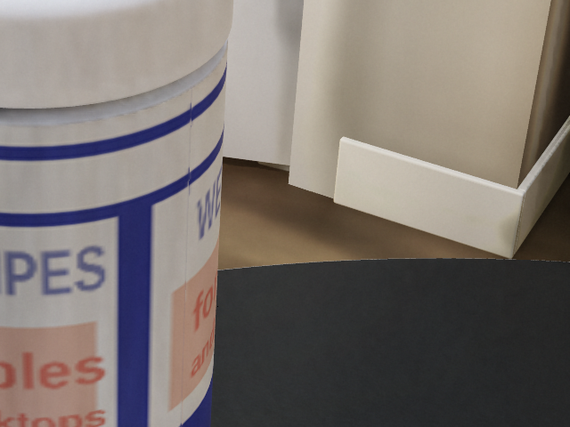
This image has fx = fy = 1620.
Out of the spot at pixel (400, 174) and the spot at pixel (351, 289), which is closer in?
The spot at pixel (351, 289)
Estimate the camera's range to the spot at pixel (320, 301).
2.1 ft
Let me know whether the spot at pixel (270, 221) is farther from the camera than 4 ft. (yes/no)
Yes
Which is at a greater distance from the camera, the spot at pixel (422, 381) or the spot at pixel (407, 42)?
The spot at pixel (407, 42)
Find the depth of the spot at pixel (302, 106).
6.9 ft
